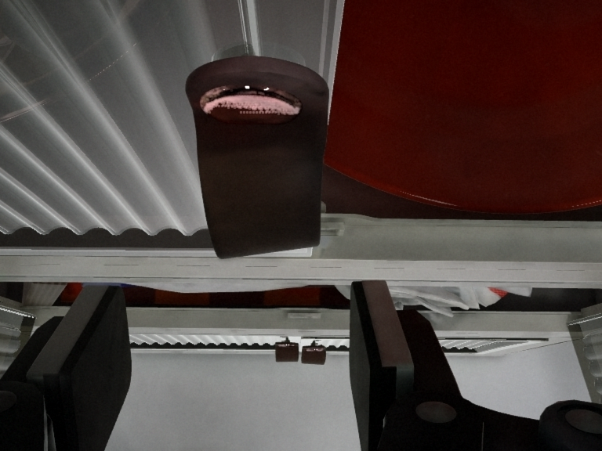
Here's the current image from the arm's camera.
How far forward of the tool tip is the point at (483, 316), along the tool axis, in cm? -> About 32.9 cm.
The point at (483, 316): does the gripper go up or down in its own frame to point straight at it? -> In the gripper's own frame, the vertical direction toward the point at (483, 316) is down.
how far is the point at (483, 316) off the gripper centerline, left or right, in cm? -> 13.9 cm right to line up with the point at (483, 316).
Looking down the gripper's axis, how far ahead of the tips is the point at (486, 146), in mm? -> 138 mm or so.
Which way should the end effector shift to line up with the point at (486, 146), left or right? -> Right, judging by the image.
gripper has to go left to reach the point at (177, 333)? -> Yes
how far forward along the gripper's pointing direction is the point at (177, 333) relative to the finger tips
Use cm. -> Roughly 36.6 cm ahead of the tips.
